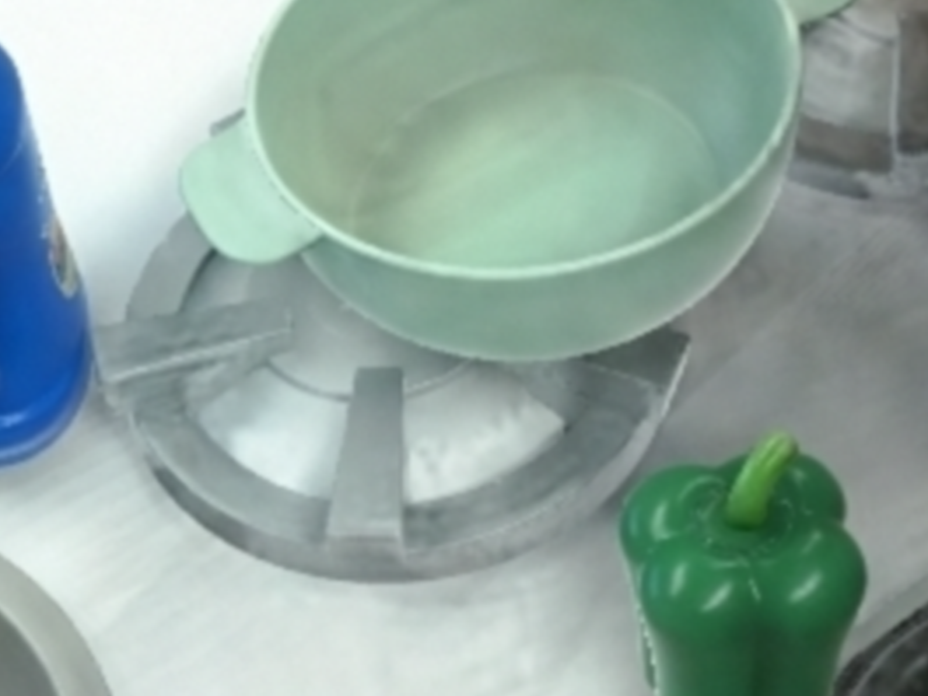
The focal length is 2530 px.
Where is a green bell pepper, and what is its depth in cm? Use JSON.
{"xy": [737, 585], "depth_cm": 48.5}
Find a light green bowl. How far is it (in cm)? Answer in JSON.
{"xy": [586, 197], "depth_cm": 57.7}
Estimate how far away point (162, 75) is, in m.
0.678
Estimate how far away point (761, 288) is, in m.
0.603
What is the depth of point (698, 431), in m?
0.579
